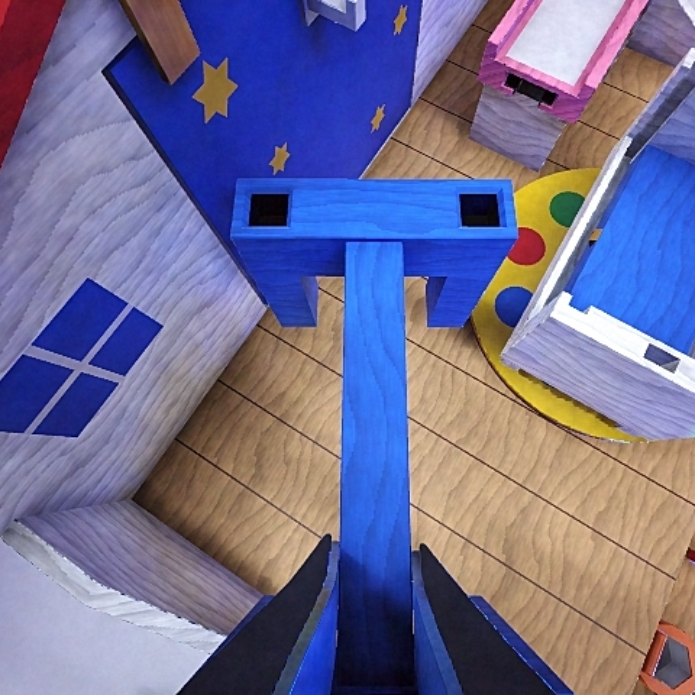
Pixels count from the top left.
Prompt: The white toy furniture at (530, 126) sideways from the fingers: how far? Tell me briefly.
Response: That's 7.3 cm to the right.

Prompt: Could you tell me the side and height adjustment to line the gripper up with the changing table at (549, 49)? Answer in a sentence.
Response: Move the gripper 7.3 cm to the right and 14.3 cm up.

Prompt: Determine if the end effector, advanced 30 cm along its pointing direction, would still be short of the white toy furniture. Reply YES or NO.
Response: NO.

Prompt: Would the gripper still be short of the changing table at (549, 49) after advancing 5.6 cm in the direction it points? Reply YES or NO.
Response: YES.

